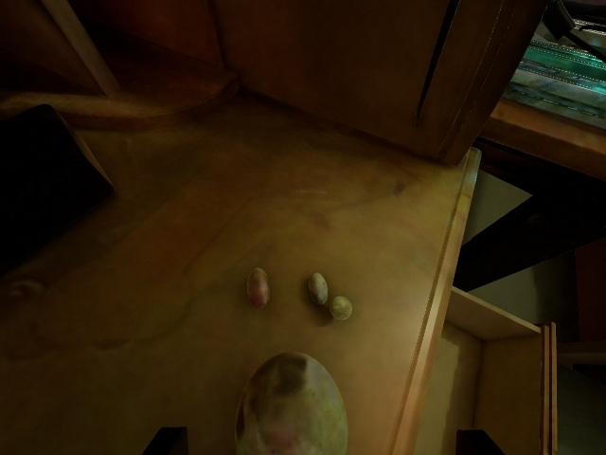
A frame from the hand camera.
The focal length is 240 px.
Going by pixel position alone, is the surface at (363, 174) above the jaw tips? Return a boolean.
true
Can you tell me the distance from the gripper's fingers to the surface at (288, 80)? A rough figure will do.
11 inches
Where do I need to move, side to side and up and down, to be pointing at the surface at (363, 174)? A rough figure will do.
2 inches right, 4 inches up
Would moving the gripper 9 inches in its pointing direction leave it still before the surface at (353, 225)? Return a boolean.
false
